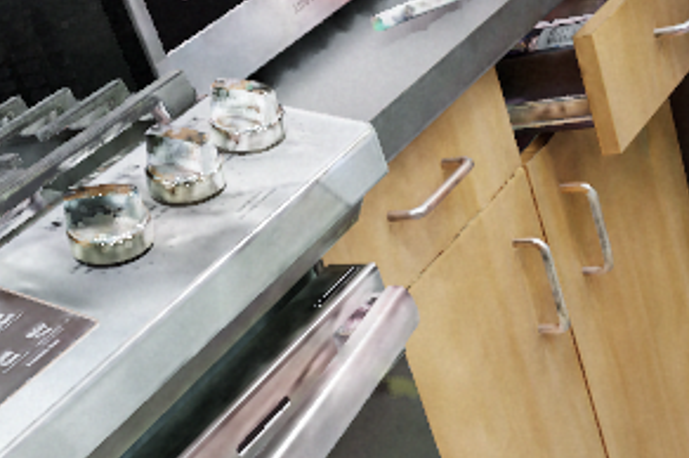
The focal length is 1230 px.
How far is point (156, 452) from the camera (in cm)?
74.1
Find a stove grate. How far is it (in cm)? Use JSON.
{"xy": [119, 116], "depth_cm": 81.3}
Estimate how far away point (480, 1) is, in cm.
111.7
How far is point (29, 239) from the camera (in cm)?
73.2
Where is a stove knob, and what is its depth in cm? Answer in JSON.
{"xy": [178, 175], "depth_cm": 73.3}
